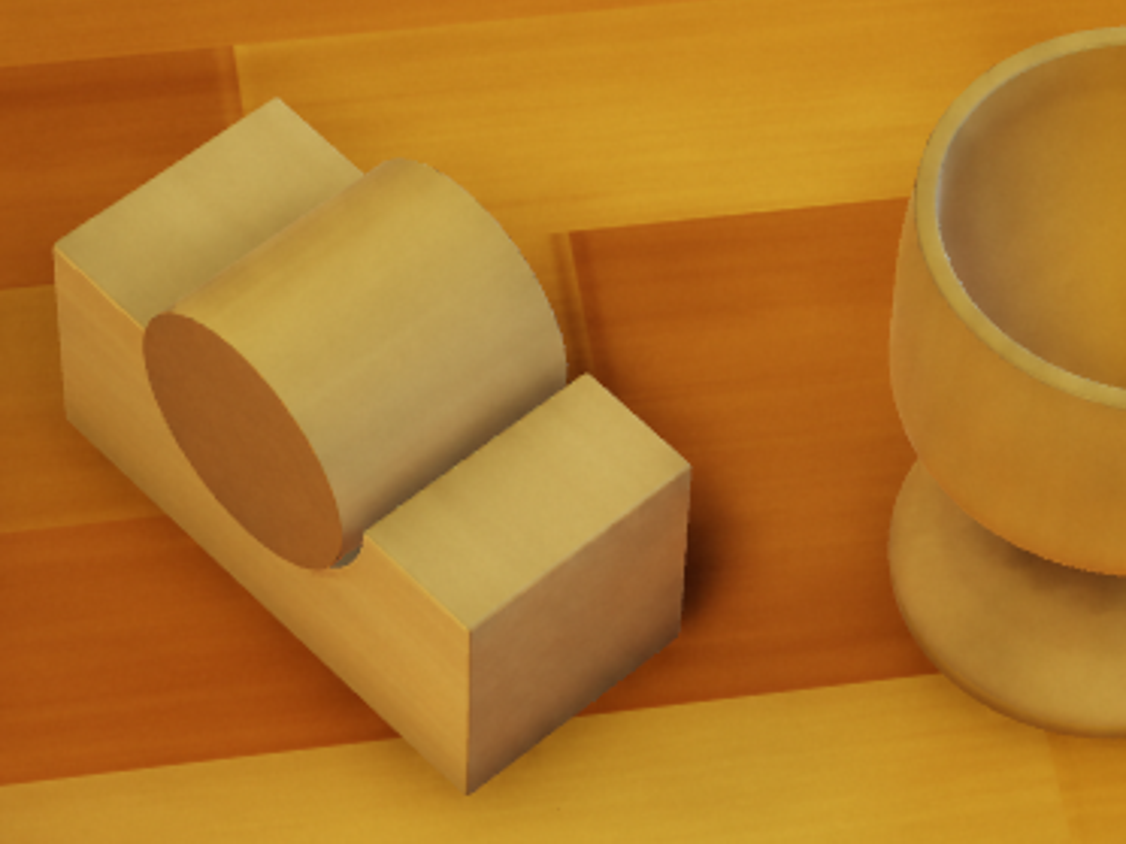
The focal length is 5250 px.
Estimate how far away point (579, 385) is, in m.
0.502
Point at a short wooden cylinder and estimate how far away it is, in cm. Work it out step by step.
Location: (367, 334)
Endpoints: (196, 471), (520, 253)
Span in pixels = sqrt((520 - 196)^2 + (471 - 253)^2) = 391 px
Real span: about 3.9 cm
Depth = focal length * real span / span in pixels = 5250 * 3.9 / 391 = 52.4 cm
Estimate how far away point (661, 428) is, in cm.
53.6
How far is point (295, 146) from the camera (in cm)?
51.6
